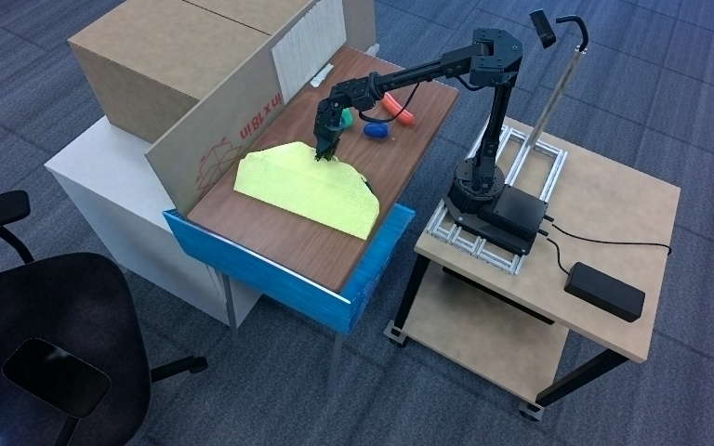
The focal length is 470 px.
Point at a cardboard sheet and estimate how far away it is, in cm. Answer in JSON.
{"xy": [217, 141], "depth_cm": 96.2}
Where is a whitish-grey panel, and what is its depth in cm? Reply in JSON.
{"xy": [306, 48], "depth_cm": 113.1}
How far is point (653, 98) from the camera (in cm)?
224.5
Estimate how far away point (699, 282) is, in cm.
169.4
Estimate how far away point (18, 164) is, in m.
1.782
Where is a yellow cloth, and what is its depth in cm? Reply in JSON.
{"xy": [272, 177], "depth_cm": 96.7}
